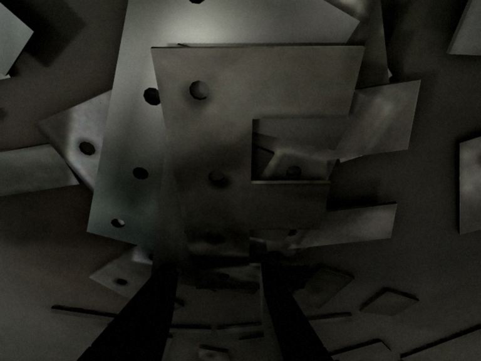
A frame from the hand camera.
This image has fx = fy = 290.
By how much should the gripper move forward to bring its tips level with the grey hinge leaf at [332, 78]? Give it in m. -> 0.008 m.
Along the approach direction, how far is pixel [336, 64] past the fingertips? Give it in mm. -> 8 mm.
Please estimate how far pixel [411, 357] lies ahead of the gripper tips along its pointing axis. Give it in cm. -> 1.4 cm.
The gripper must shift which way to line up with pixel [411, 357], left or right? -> Right.
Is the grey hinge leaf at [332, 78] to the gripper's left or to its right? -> Right.
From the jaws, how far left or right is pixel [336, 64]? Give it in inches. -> Right: 1.2 in.
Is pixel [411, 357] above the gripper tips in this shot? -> No.
